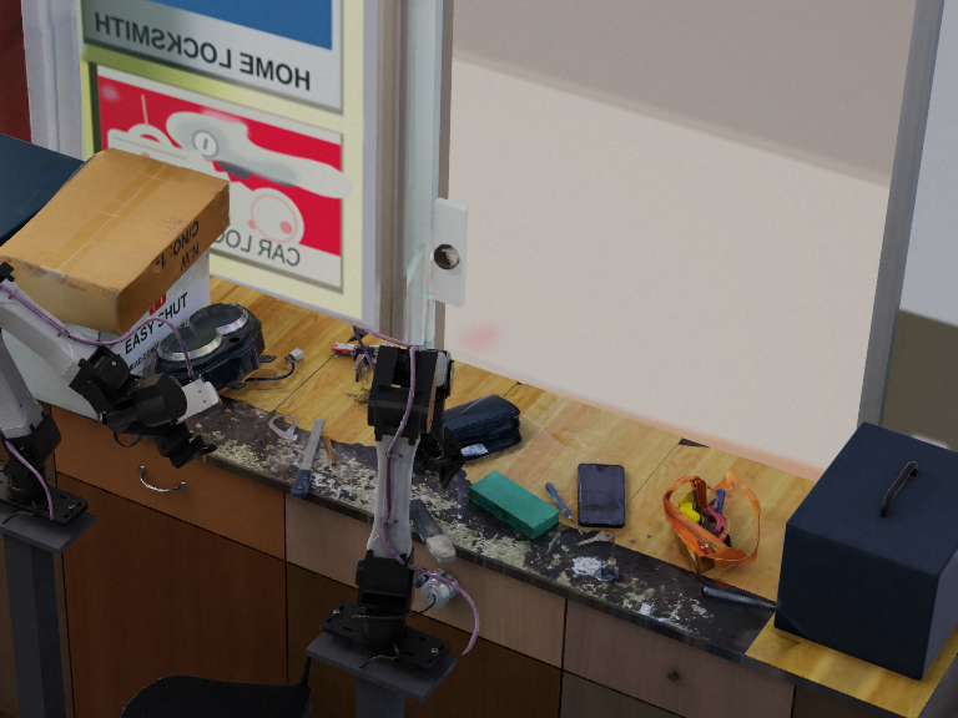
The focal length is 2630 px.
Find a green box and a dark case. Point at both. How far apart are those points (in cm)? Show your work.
Green box: at (539, 517), depth: about 430.4 cm
Dark case: at (901, 490), depth: about 409.4 cm
Gap across the image: about 56.1 cm
Depth gap = 430.4 - 409.4 = 21.0 cm
Distance = sqrt(gap across the image^2 + depth gap^2) = sqrt(56.1^2 + 21.0^2) = 59.9 cm
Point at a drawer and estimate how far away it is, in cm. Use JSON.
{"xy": [687, 670], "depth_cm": 417.6}
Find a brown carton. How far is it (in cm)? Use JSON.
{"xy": [140, 223], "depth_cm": 451.2}
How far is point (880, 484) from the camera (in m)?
4.105
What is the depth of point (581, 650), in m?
4.273
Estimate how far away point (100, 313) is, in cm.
439.3
